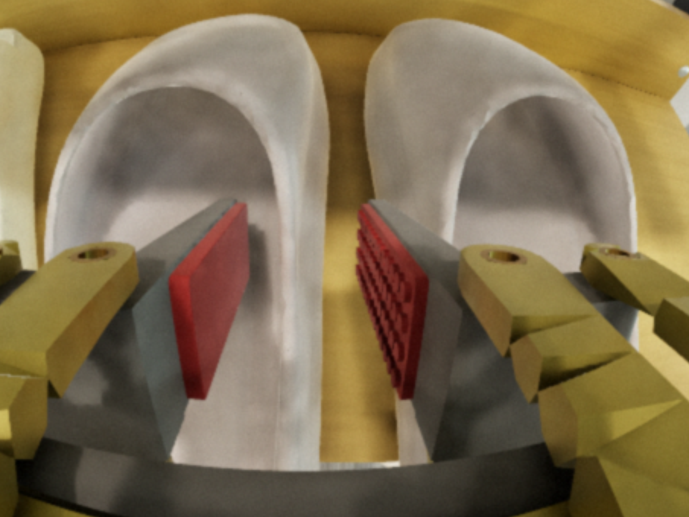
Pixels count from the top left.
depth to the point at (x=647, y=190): 7.4 in
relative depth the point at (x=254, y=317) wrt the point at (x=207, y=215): 1.4 in
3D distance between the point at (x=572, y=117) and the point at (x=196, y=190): 6.6 in
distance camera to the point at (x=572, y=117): 6.0 in
